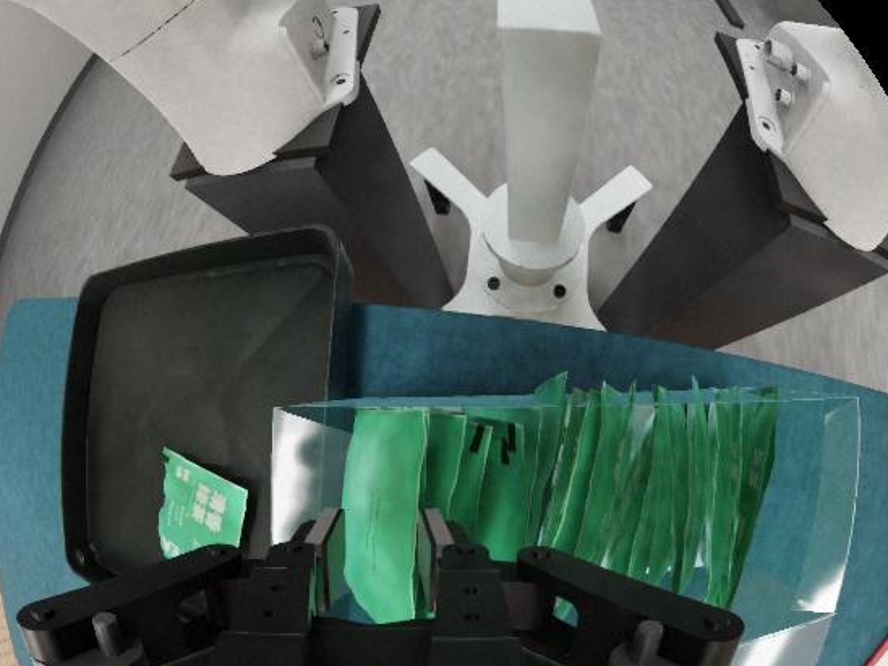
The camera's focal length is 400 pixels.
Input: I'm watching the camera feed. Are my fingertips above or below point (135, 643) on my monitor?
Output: Above.
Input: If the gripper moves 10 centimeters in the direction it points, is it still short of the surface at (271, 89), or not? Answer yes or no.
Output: No.
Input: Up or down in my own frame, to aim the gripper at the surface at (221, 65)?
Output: Up.
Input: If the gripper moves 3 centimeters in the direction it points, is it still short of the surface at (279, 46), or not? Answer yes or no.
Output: Yes.
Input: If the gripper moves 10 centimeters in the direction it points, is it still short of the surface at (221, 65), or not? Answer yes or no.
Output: No.
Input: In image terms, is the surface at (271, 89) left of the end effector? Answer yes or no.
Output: Yes.
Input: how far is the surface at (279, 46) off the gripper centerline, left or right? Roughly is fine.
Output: 7 centimeters left.
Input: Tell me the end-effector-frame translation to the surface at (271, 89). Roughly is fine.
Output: 8 centimeters left, then 26 centimeters up, then 8 centimeters forward.
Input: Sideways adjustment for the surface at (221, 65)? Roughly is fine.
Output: 11 centimeters left.
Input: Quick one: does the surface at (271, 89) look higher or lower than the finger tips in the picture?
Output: Higher.
